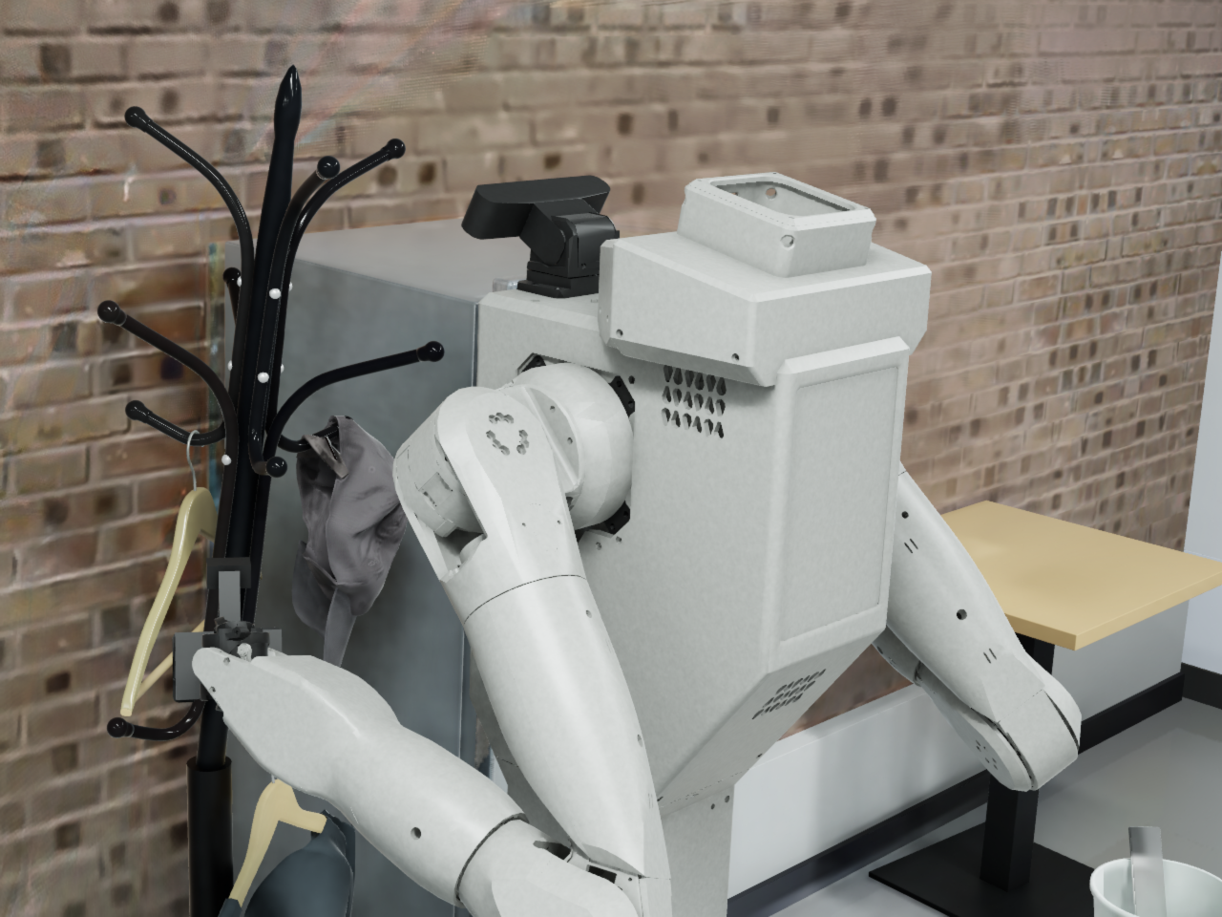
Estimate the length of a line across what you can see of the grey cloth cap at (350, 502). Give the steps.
Physical span ~ 26.8 cm
Opposite edges: (346, 644), (353, 420)
Apparent span = sqrt((353 - 346)**2 + (644 - 420)**2) = 224 px
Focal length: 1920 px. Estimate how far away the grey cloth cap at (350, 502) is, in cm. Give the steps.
Distance = focal length * physical span / apparent span = 1920 * 26.8 / 224 = 229.7 cm
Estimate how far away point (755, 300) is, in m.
1.575
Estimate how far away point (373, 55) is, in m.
2.792
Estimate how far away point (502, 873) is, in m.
1.555
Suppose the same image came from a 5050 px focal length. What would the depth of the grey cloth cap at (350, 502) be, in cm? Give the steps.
Distance = focal length * physical span / apparent span = 5050 * 26.8 / 224 = 604.2 cm
